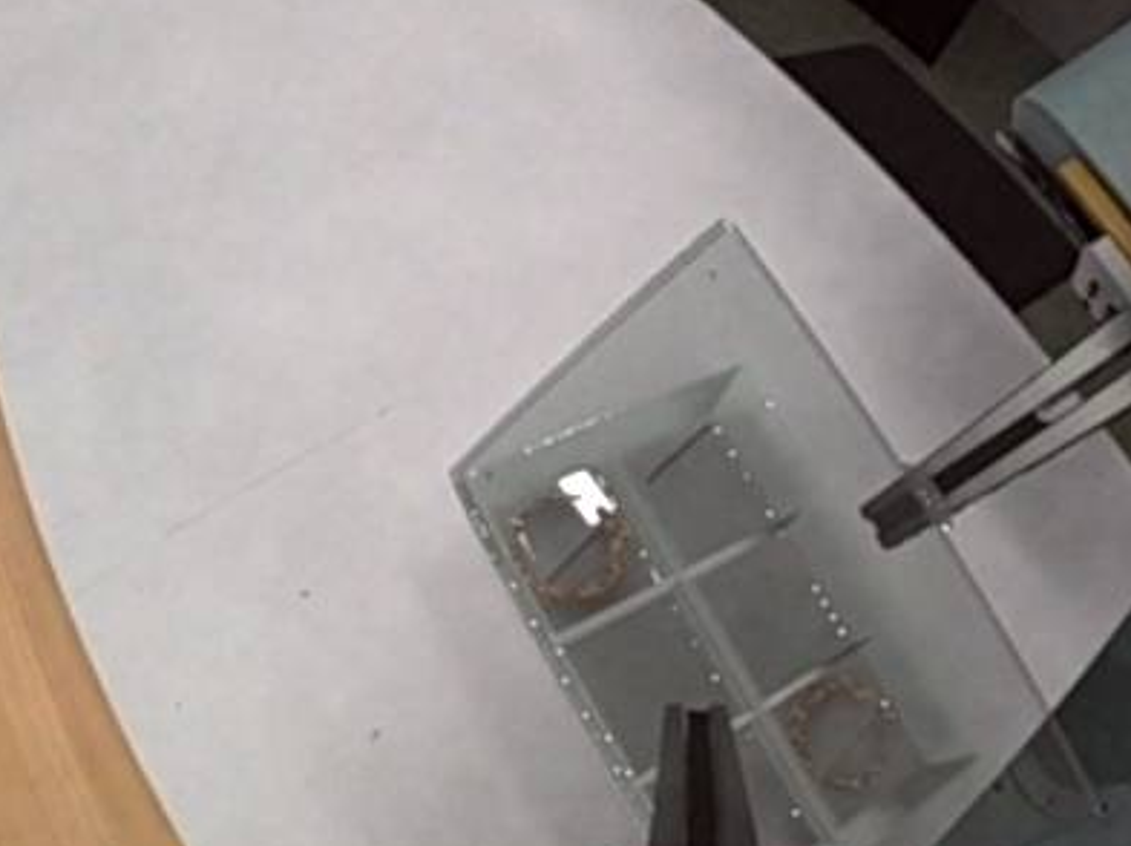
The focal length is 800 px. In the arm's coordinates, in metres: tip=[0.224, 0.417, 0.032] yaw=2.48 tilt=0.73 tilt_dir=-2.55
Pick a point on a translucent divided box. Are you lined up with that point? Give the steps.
Translucent divided box: at (890, 692)
Where the gripper would land if it went straight down: (629, 780)
Error right in the image ≈ 0.051 m
Error up in the image ≈ 0.017 m
Image right, in the arm's axes = (cos(yaw), sin(yaw)) = (cos(2.48), sin(2.48)) = (-0.789, 0.614)
Image up, in the arm's axes = (-sin(yaw), cos(yaw)) = (-0.614, -0.789)
Move = error right × image right + error up × image up = 0.051 × (-0.789, 0.614) + 0.017 × (-0.614, -0.789) = (-0.051, 0.018) m
New position = tip + move = (0.224, 0.417) + (-0.051, 0.018) = (0.173, 0.435) m
Length of the move = √((-0.051)² + 0.018²) = 0.054 m
Lined up (within 0.02 m)? 0.054 ≥ 0.02, so no
